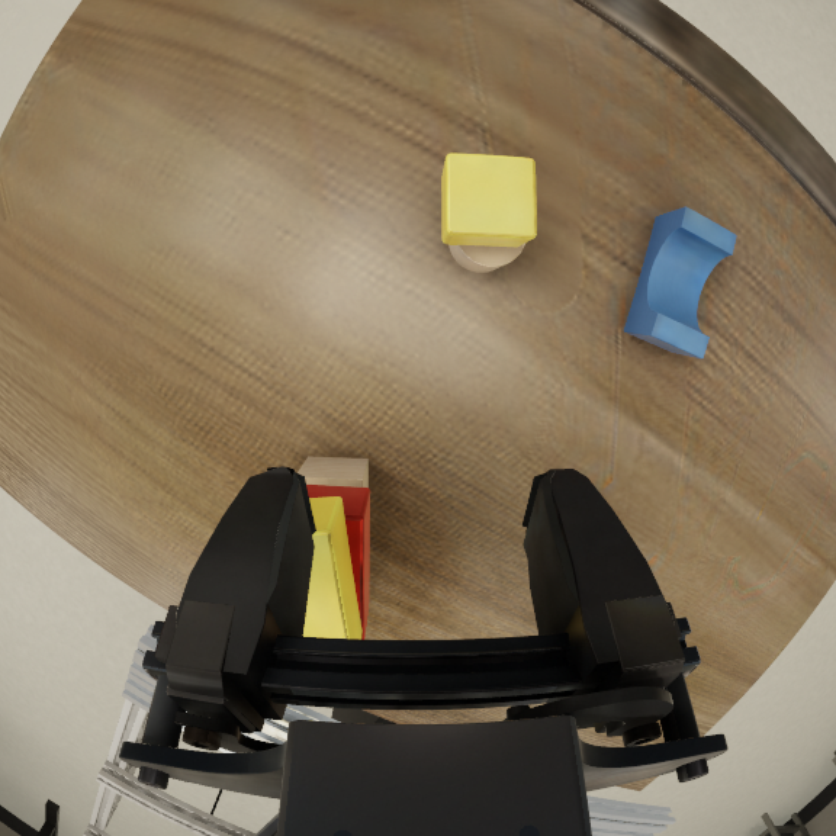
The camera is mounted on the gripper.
Measured from the fingertips, the blue arch located at [694, 251] is 7 inches away.
Compared with the jaws, the wooden block located at [334, 466] is off to the left.
To be in line with the yellow block located at [494, 196], the fingertips should slide 1 inch to the right.
The wooden cylinder sits 4 inches from the gripper's fingertips.
